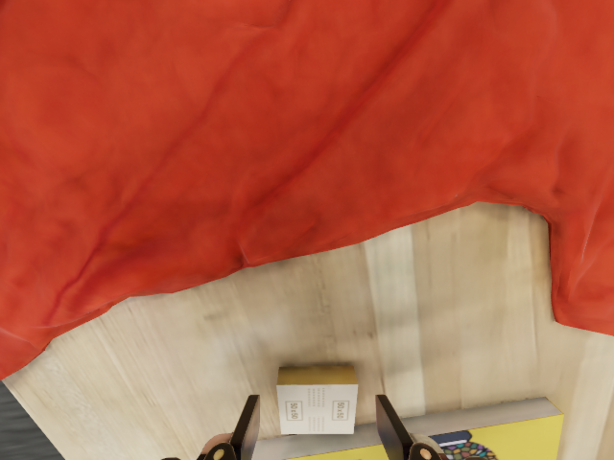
<question>From the camera's perspective on the wrist, up or down to point at the spot at pixel (x=187, y=437)?</question>
<answer>Down.</answer>
<question>Shift the hand to face the spot at pixel (x=50, y=408): how much over and up or down (millimetres)?</question>
<answer>Left 194 millimetres / down 14 millimetres.</answer>
<question>Robot self-check: advance 10 millimetres in gripper direction; still short of the spot at pixel (x=187, y=437)?</question>
<answer>Yes.</answer>
<question>How far past the fingertips, in the pointing direction, is the spot at pixel (x=158, y=453) (millimetres)?</question>
<answer>~33 millimetres.</answer>
<question>Is the spot at pixel (x=158, y=453) sitting left or right of the fingertips?</question>
<answer>Left.</answer>
<question>How far forward along the gripper's axis does the spot at pixel (x=50, y=408) sit relative to the gripper's fingertips (millimetres)?</question>
<answer>~13 millimetres.</answer>
